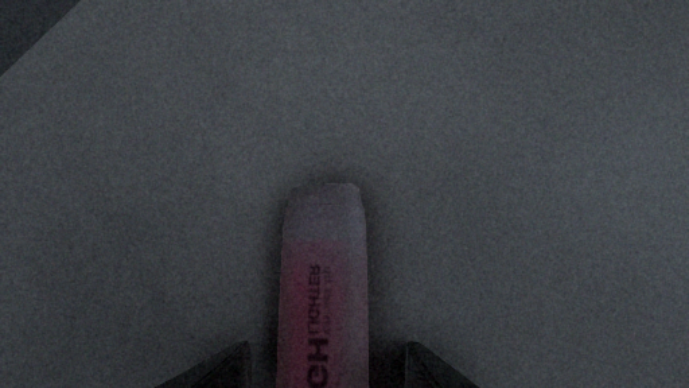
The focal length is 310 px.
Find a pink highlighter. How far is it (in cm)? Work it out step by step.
Position in the image: (327, 307)
Edge pixels: (279, 285), (367, 285)
Apparent size = 367 - 279 = 88 px
Actual size: about 2.4 cm
Depth = focal length * actual size / apparent size = 310 * 2.4 / 88 = 8.5 cm
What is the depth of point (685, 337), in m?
0.076
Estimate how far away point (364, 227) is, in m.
0.086
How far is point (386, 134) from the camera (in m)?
0.100
